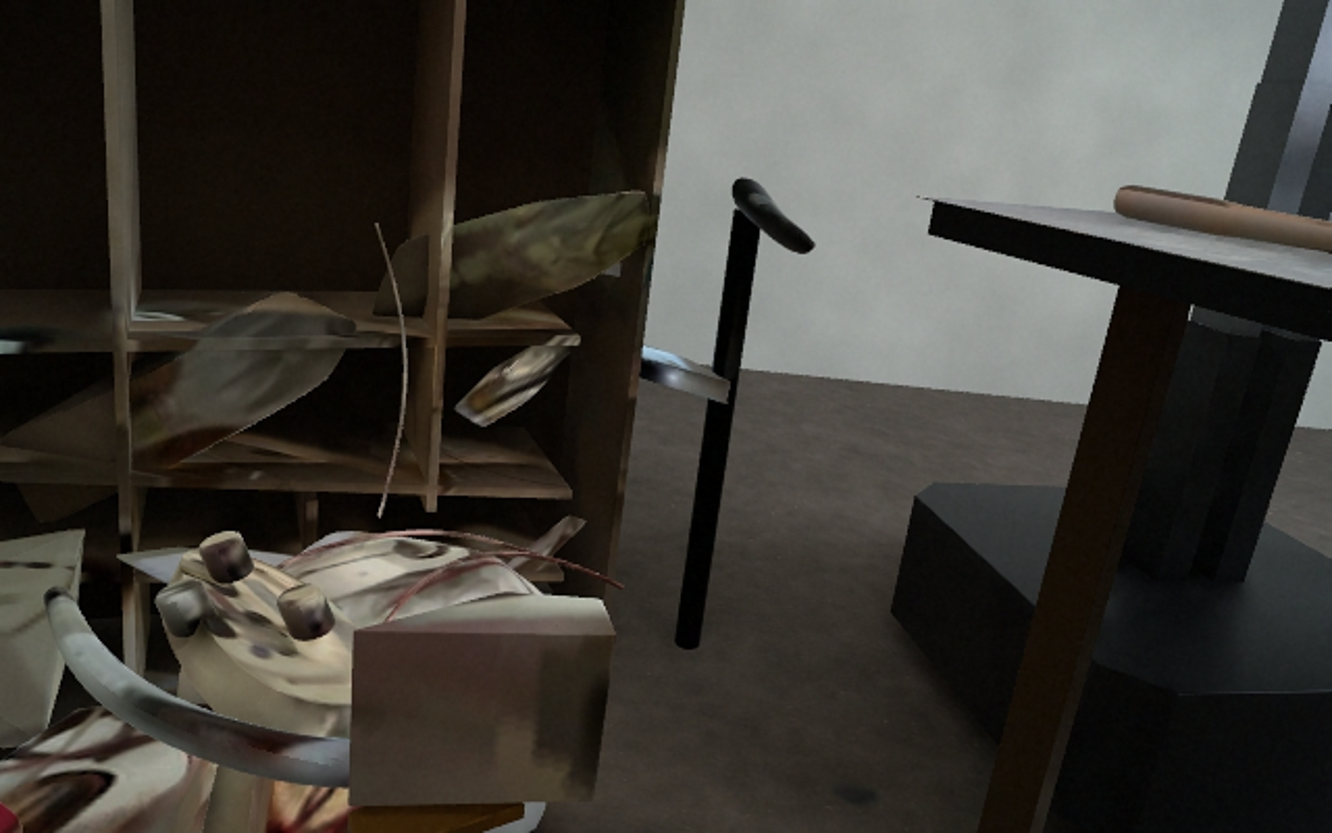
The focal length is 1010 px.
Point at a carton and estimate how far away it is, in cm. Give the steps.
Location: (506, 665)
Opposite edges: (352, 698), (607, 698)
Apparent span = 607 - 352 = 255 px
Actual span ≈ 12.3 cm
Distance = focal length · actual span / apparent span = 1010 · 12.3 / 255 = 48.7 cm
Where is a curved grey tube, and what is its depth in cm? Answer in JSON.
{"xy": [109, 686], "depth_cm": 55.9}
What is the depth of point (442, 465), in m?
1.35
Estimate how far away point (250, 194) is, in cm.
132.0
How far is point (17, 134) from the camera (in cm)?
120.2
